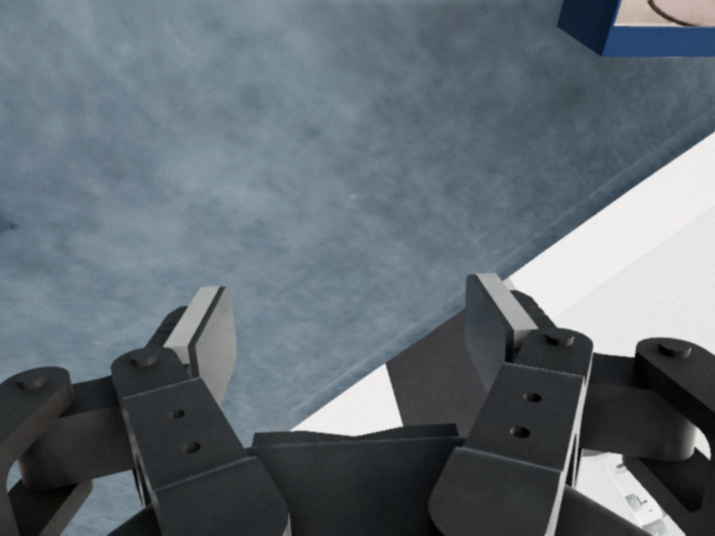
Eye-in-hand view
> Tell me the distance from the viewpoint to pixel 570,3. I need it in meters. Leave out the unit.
0.224
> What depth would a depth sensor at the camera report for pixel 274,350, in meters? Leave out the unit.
0.379
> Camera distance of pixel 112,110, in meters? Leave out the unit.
0.269
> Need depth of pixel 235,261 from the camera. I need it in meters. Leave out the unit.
0.332
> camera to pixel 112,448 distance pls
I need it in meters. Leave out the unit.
0.108
